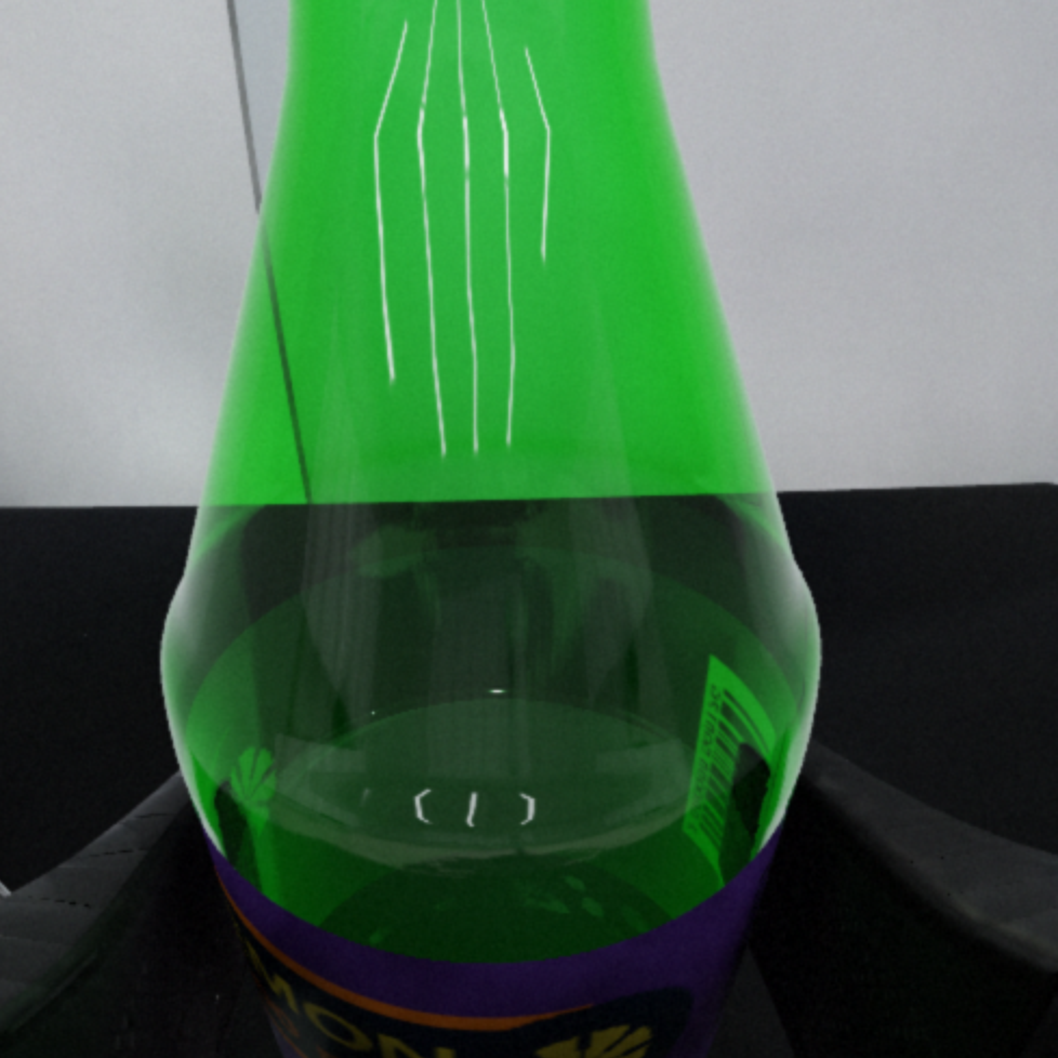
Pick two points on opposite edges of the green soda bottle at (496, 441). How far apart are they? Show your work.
Real size: about 4.1 cm
Edges: (201, 493), (750, 398)
Apparent size = sqrt((750 - 201)^2 + (493 - 398)^2) = 557 px
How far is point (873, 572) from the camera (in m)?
0.359
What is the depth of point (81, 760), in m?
0.304
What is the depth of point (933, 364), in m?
0.382
